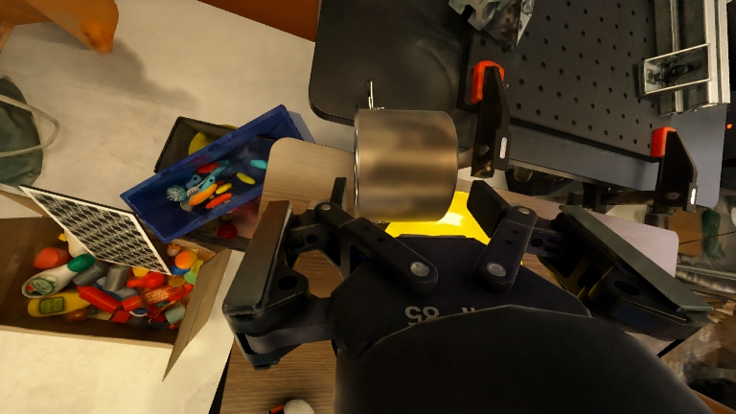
how far forward along the gripper's pointing direction is pixel (471, 230) relative to the finger tips
In cm, please.
=> around 6.0 cm
How far ahead of your fingertips is pixel (471, 234), counting only the way the gripper faces? In cm, please.
=> around 5.7 cm
I need to know whether pixel (456, 52) is less than 20 cm from the hand's fingertips. True or false?
=> true
Q: in the end effector's frame, how should the end effector translate to align with pixel (471, 230)? In cm, please.
=> 9.3 cm right, 8.9 cm down
Find the left/right offset of pixel (471, 234) relative to the tips of the gripper. In cm, please.
=> 9.3 cm right
In the wrist cam, what up/down offset separates the end effector's pointing axis from pixel (471, 234)? In cm, please.
=> 9.3 cm down
